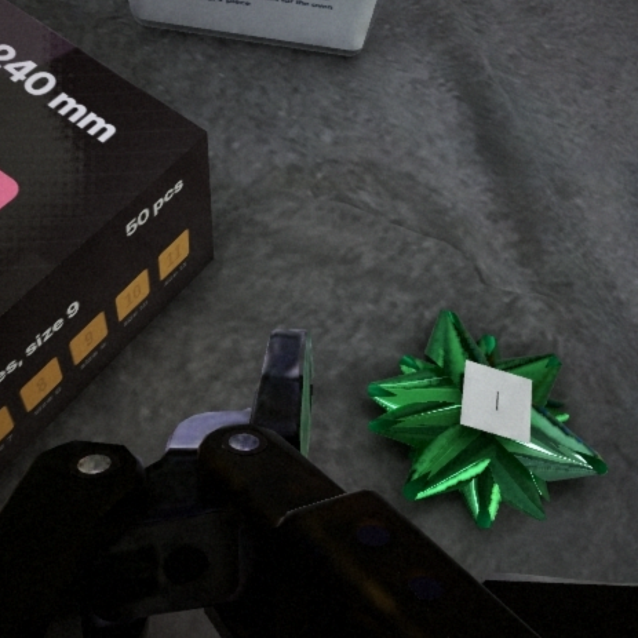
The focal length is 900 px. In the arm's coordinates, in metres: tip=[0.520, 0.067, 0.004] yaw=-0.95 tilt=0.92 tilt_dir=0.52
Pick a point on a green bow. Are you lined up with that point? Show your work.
Green bow: pixel (481, 438)
Where the gripper would land, going straight down: (409, 511)
Error right in the picture ≈ 0.017 m
Error up in the picture ≈ 0.017 m
Picture right, in the arm's axes = (cos(yaw), sin(yaw)) = (cos(-0.95), sin(-0.95)) = (0.582, -0.813)
Picture up, in the arm's axes = (-sin(yaw), cos(yaw)) = (0.813, 0.582)
Move = error right * picture right + error up * picture up = 0.017 * (0.582, -0.813) + 0.017 * (0.813, 0.582) = (0.024, -0.004) m
Goal = tip + move = (0.520, 0.067) + (0.024, -0.004) = (0.544, 0.063) m
Length of the move = sqrt(0.024^2 + (-0.004)^2) = 0.024 m
Lined up (within 0.02 m)? 0.024 >= 0.02, so no
